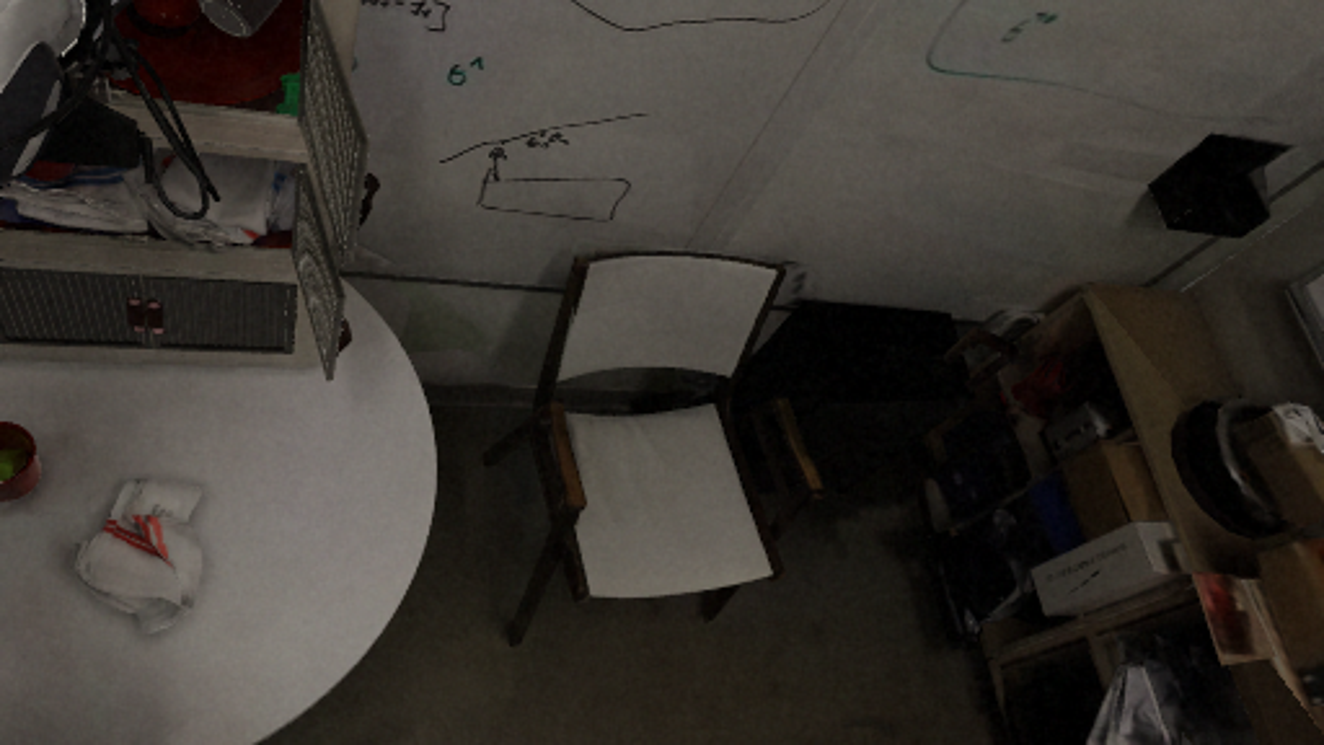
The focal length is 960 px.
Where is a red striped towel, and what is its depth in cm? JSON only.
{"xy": [148, 585], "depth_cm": 129.9}
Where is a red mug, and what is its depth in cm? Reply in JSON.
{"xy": [9, 435], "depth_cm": 131.9}
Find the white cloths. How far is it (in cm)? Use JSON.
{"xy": [76, 208], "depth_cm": 120.2}
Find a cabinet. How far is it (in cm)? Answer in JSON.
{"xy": [94, 291], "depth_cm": 130.7}
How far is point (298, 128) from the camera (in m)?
1.078
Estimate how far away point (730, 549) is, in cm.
206.0
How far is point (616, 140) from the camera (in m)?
1.630
